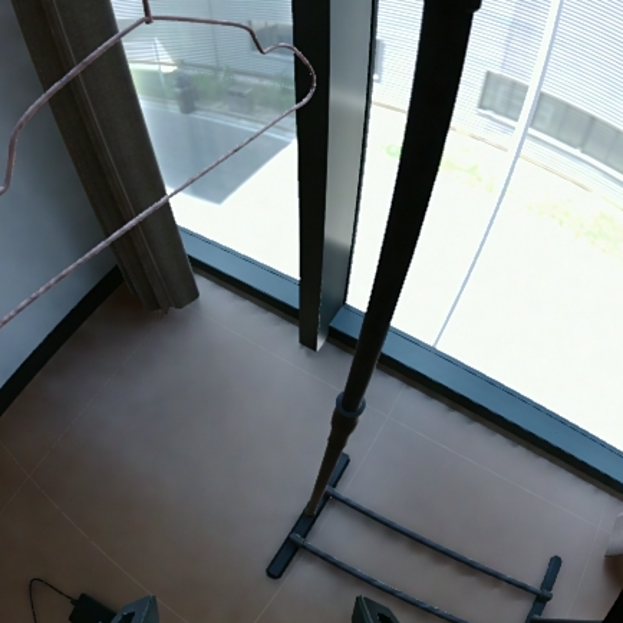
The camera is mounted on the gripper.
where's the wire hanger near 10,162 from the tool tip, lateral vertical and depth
0.126 m to the left; 0.159 m up; 0.088 m forward
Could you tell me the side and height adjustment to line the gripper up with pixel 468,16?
0.072 m to the right; 0.189 m up
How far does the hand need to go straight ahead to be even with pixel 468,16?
0.020 m
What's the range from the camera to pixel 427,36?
0.113 m
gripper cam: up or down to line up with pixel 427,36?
up
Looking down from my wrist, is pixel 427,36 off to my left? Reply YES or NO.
NO
